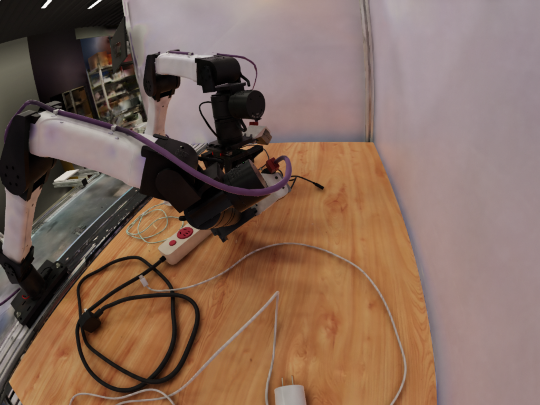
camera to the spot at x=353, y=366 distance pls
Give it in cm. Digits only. 24.4
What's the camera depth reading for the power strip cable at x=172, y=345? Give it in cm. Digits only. 28.8
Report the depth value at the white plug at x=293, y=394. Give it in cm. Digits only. 20.1
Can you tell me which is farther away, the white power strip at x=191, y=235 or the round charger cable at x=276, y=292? white power strip
